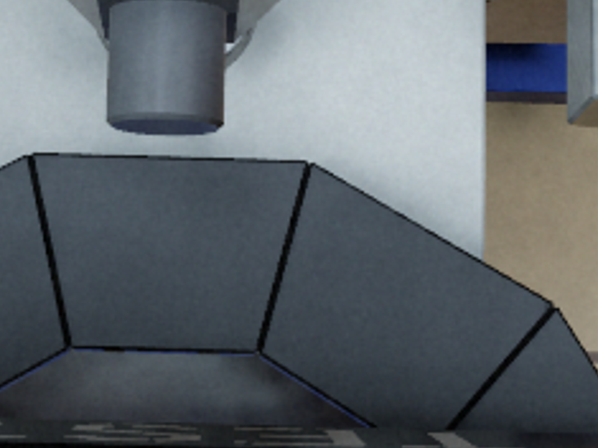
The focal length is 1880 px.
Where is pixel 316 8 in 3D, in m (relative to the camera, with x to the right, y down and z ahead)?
(0.002, -0.018, 0.157)

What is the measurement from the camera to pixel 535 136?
0.266 m

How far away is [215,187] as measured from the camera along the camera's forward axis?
151 millimetres

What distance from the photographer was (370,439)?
0.120 metres

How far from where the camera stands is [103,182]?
15.0cm

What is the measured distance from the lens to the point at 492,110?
0.266 meters

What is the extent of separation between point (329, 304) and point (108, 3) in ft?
0.153

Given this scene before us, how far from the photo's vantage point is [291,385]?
16.3 cm

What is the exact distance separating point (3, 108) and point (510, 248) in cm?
12.3

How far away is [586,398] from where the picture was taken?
0.494 feet

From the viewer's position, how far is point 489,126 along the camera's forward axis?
26.6cm

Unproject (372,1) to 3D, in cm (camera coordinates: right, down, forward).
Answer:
(0.6, -1.9, 15.7)

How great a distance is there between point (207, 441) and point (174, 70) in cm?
2.3

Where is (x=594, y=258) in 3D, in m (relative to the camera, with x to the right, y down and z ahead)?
(0.041, 0.005, 0.264)

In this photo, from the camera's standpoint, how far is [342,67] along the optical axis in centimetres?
15.6
